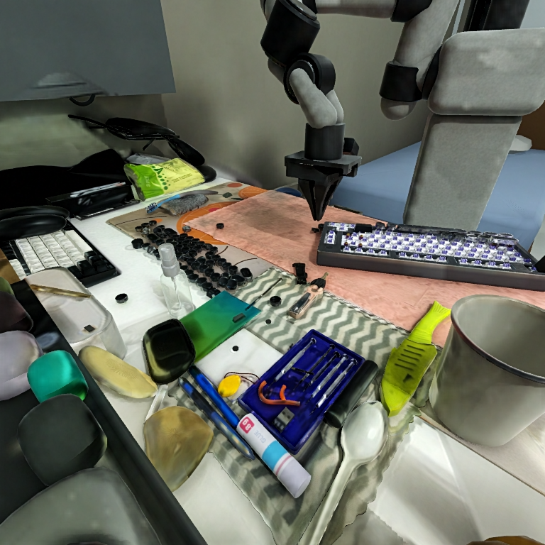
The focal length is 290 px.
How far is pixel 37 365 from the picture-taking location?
172 mm

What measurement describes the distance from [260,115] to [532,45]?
38.70 inches

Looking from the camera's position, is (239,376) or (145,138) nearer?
(239,376)

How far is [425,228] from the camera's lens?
522 mm

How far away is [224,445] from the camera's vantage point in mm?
251

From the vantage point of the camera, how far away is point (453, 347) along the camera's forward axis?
9.10 inches

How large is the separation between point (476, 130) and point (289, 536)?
29.67 inches

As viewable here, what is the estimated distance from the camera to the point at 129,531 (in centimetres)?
11.5

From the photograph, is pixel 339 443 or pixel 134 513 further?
pixel 339 443

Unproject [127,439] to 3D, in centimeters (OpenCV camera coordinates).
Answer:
(-7.8, 9.0, 15.5)

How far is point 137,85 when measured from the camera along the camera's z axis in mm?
732

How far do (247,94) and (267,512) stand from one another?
1.34 metres

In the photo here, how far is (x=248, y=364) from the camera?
12.41 inches

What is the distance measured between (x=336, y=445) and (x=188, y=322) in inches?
8.80

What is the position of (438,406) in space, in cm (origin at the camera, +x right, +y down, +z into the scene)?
(15.2, 12.3, 26.3)

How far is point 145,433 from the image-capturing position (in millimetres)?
247

